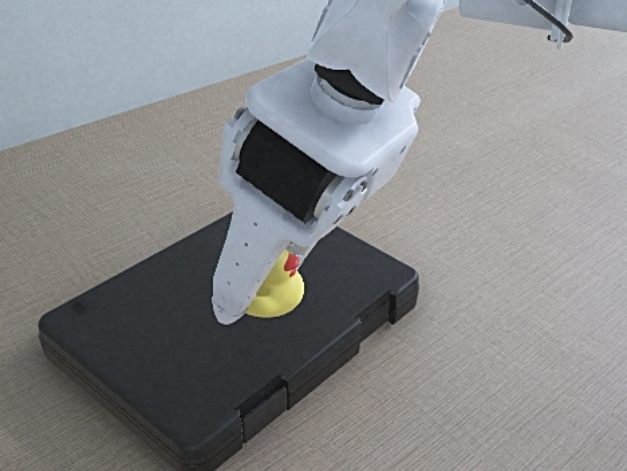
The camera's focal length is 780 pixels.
Q: Looking at this photo, what's the depth of point (117,159) (cm)? A rough figure will do.
A: That's 51 centimeters.
Q: Under 100 centimeters from the camera, point (253,38)? Return a boolean.
A: True
Q: How far does the camera sit from point (327,440) (cm)? A rough figure will do.
A: About 33 centimeters.
